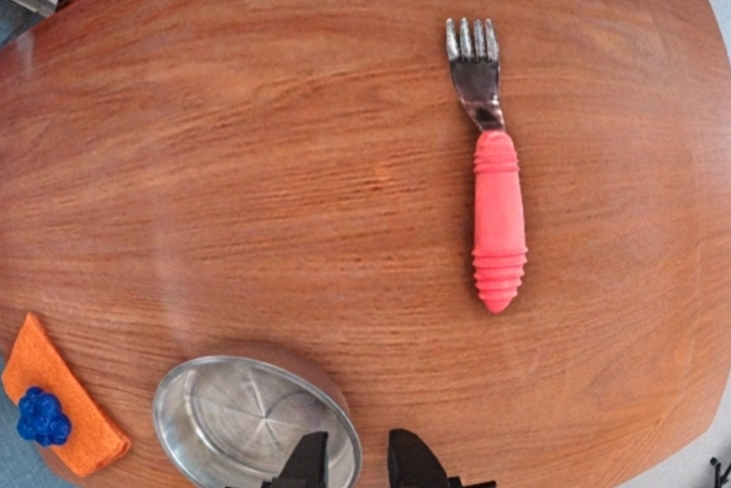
The lateral correction needed for the folded cloth at column 103, row 447 is to the left.
The lateral correction needed for pixel column 153, row 391 is to the left.
The lateral correction needed for pixel column 555, row 483 is to the right.
